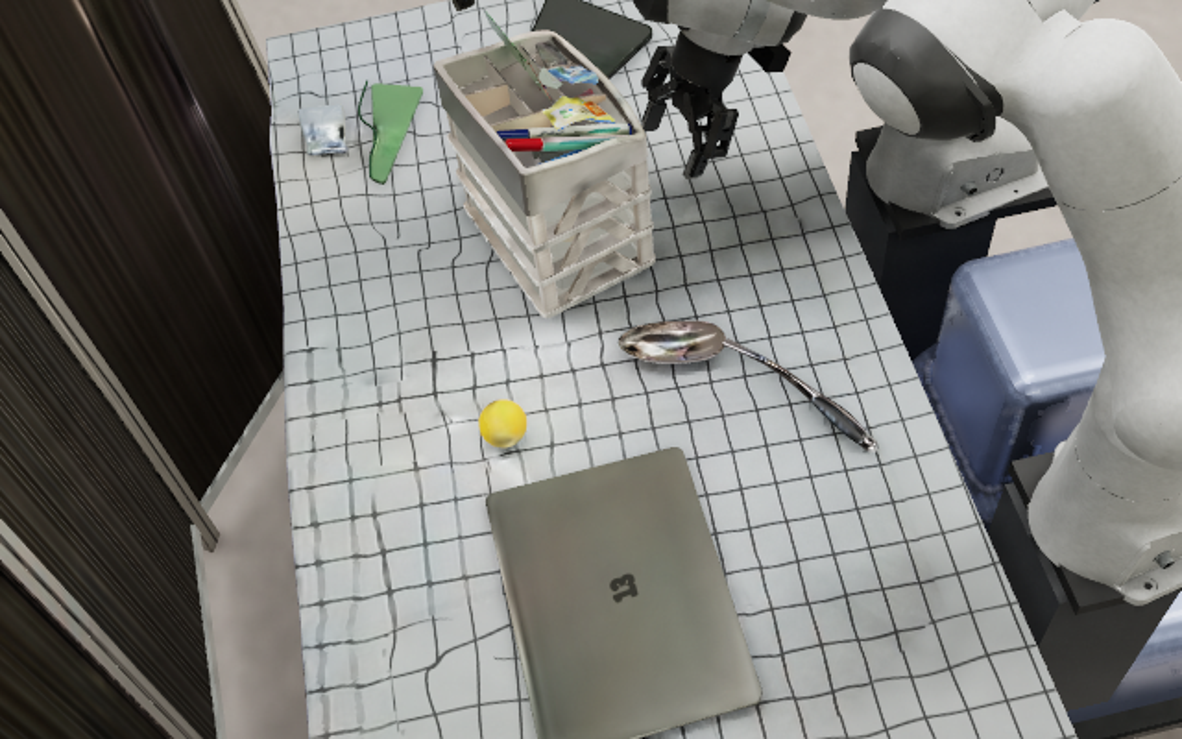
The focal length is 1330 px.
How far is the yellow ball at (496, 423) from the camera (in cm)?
144.1
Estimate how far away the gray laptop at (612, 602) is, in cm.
134.2
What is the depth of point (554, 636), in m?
1.325
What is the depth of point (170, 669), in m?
1.831
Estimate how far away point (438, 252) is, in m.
1.639
